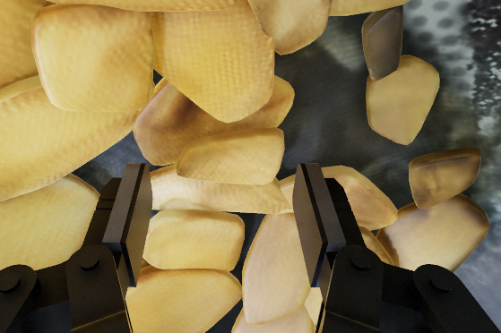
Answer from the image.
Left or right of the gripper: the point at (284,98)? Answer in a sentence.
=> The side of the gripper that the point at (284,98) is on is the right.
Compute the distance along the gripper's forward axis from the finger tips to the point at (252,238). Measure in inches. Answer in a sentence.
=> The forward distance from the fingertips along the gripper's pointing direction to the point at (252,238) is 0.8 in.
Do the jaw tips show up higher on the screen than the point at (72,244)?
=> Yes.
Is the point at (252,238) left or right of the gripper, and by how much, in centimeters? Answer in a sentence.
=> The lateral move that lines the hand up with the point at (252,238) is 1.5 cm to the right.
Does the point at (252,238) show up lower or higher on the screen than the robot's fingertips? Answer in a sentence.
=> The point at (252,238) is lower in the 2D image.
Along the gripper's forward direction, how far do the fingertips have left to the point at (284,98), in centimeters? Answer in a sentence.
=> The forward offset of the point at (284,98) from the gripper's fingertips along the approach axis is 1.4 cm.
